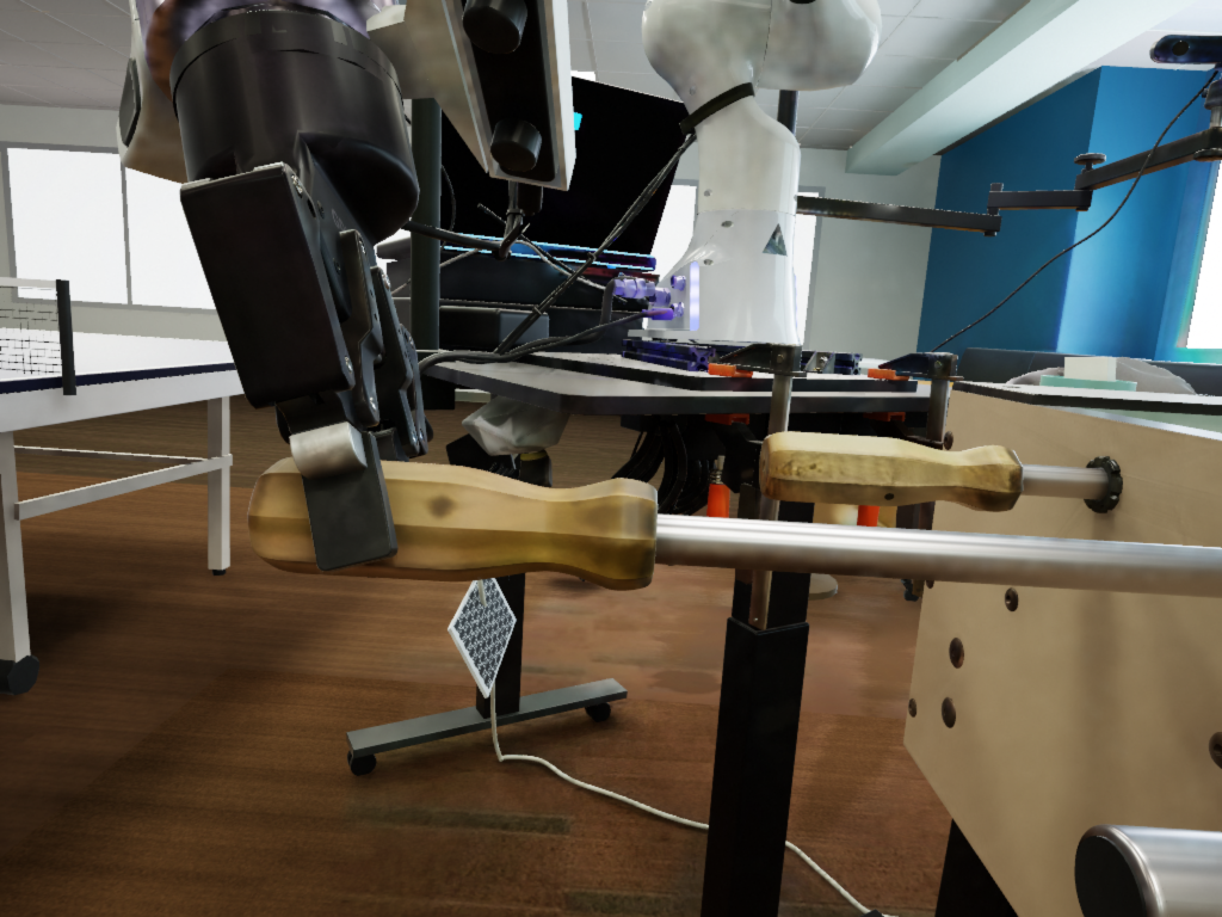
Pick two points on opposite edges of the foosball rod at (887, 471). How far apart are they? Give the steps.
Actual size ≈ 17.5 cm
Opposite edges: (759, 464), (1108, 484)
Size in the image = sqrt((1108 - 759)^2 + (484 - 464)^2) = 350 px
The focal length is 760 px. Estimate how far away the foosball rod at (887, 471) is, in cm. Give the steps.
Distance = focal length * actual size / size in the image = 760 * 17.5 / 350 = 38.0 cm
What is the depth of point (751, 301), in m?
0.810
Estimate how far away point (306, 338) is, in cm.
19.6
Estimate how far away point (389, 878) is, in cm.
118.7
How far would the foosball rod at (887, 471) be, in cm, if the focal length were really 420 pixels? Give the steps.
Distance = focal length * actual size / size in the image = 420 * 17.5 / 350 = 21.0 cm
